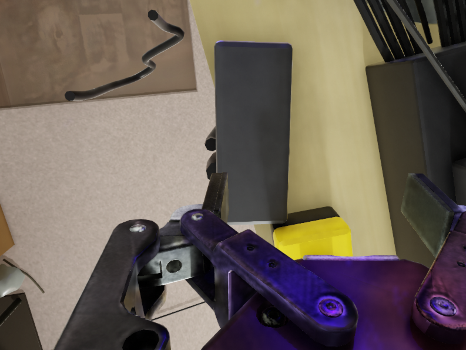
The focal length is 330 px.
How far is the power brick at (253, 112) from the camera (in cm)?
28.3
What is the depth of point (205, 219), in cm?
11.2
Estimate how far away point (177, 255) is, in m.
0.108
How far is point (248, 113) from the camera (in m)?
0.274
